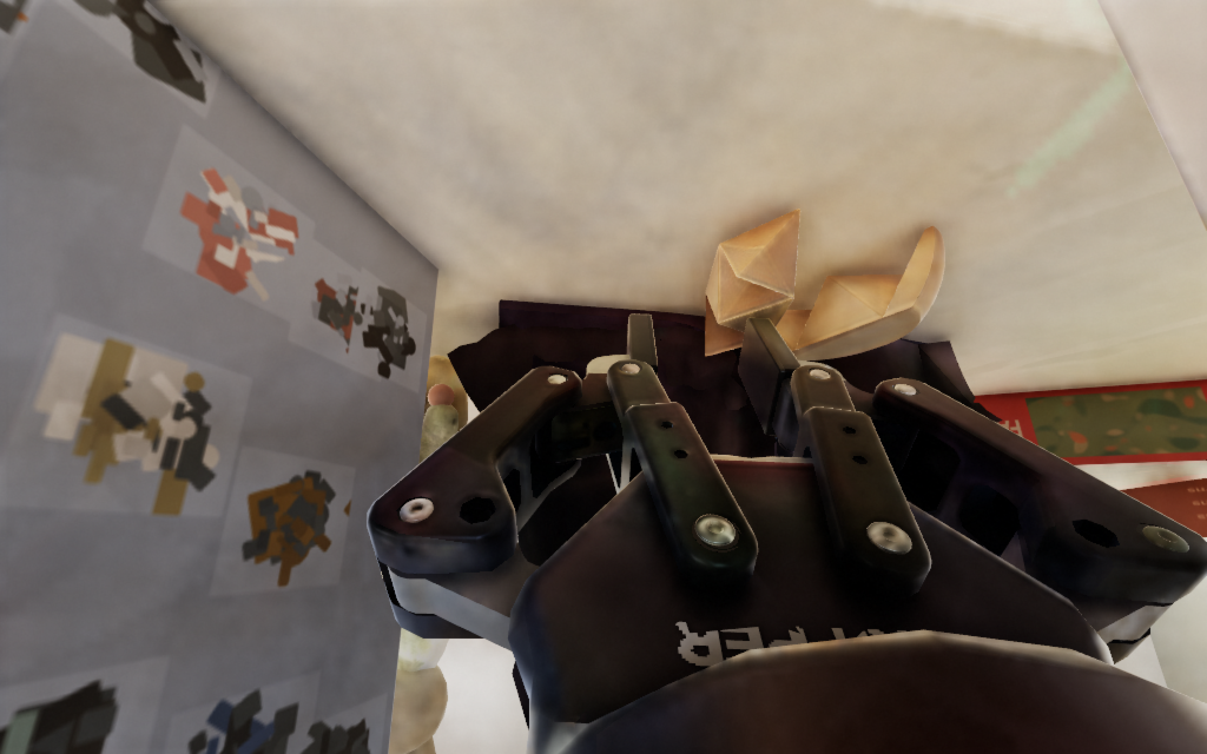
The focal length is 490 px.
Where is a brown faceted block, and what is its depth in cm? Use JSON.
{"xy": [770, 282], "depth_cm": 14.4}
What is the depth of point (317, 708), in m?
0.107
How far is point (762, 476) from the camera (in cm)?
9.2
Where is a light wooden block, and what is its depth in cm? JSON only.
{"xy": [842, 331], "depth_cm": 16.9}
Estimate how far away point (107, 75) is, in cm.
8.1
